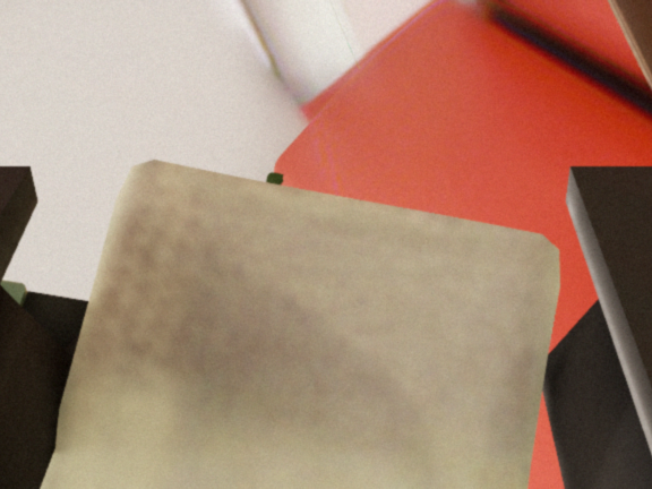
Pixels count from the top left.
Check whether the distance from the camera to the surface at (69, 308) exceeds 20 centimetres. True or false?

False

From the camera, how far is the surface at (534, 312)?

7.5 centimetres

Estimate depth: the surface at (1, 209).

6.5 centimetres

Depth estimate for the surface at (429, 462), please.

7.3 centimetres

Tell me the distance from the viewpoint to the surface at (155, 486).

7.4 centimetres

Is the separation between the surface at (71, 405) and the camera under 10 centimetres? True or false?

True

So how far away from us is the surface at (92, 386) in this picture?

7.5 centimetres

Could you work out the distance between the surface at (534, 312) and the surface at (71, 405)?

3.7 centimetres

